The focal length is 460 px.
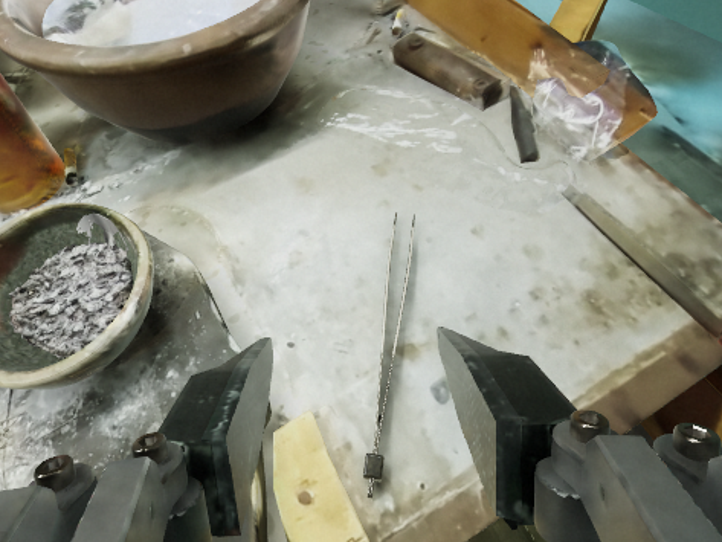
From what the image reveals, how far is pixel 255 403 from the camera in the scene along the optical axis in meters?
0.106

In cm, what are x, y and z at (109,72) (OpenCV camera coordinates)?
(-14.3, -11.2, 24.6)

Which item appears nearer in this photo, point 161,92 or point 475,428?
point 475,428

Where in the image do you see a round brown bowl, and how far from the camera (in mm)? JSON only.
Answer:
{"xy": [177, 2], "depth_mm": 337}

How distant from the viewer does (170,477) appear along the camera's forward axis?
6.8 centimetres

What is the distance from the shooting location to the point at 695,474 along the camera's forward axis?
6.6 centimetres

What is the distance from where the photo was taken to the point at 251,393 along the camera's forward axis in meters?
0.102

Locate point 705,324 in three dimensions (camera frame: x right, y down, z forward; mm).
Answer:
(189, 29, 272)

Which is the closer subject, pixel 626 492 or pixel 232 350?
pixel 626 492

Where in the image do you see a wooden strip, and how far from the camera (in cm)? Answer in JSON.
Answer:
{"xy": [312, 513], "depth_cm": 21.8}

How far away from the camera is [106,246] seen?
0.779 feet

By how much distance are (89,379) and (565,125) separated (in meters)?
0.341

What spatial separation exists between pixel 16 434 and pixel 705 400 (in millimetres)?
402

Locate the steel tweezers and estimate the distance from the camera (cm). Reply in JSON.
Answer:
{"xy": [373, 458], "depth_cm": 22.8}

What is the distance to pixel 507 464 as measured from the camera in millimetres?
83

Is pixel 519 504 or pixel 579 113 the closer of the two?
pixel 519 504

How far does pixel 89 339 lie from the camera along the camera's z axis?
21.8cm

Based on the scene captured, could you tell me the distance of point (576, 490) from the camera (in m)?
0.070

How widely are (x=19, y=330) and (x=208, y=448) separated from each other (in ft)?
0.651

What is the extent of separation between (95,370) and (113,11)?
28.5 centimetres
